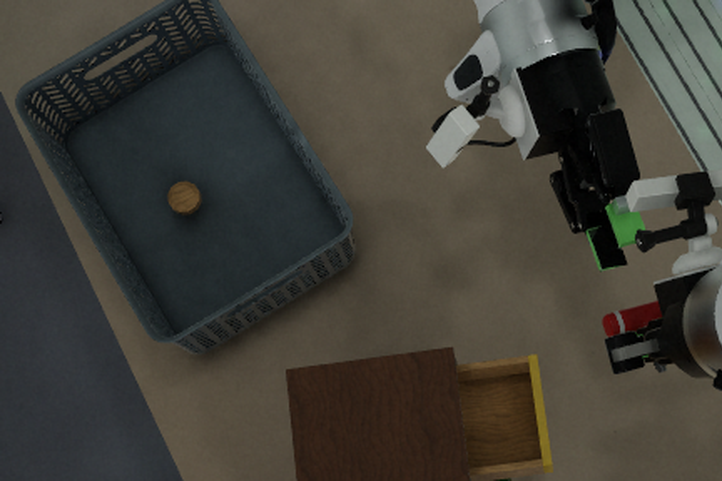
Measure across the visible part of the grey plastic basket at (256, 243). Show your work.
True size ≈ 31.9 cm
Edges: (107, 35), (273, 312)
Size in pixels = √((273 - 107)² + (312 - 35)²) = 323 px
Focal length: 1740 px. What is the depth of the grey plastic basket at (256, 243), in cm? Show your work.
Distance = focal length · true size / size in pixels = 1740 · 31.9 / 323 = 171.8 cm
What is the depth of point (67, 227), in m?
1.801
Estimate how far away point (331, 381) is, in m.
1.495
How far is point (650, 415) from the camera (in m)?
1.701
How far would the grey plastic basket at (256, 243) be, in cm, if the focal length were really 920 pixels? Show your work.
Distance = focal length · true size / size in pixels = 920 · 31.9 / 323 = 90.9 cm
